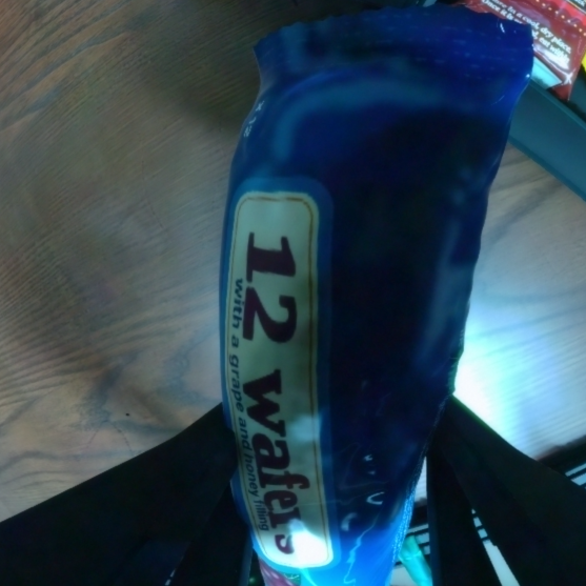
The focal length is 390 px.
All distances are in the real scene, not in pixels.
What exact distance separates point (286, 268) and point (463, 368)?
205mm

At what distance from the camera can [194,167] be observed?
0.211 meters

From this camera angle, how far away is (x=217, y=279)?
0.757ft

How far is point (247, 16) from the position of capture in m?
0.177

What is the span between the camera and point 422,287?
5.6 centimetres

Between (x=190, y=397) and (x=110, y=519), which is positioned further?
(x=190, y=397)

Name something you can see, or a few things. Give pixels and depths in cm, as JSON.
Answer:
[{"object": "blue wafer pack", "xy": [413, 145], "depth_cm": 4.8}]

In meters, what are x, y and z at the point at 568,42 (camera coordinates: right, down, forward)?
(0.107, -0.105, 0.109)

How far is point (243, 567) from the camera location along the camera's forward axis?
7.1cm

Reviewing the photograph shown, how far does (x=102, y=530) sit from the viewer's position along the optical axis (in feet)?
0.121

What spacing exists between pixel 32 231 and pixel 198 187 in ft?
0.473

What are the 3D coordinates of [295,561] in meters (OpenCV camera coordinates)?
(-0.002, 0.061, 0.076)

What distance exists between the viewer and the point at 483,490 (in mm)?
49

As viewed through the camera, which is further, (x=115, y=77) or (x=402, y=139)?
(x=115, y=77)

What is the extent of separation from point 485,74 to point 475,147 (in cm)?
1.1

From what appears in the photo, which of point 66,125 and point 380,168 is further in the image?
point 66,125

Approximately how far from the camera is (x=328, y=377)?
2.38 inches

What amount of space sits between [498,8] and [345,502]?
0.180m
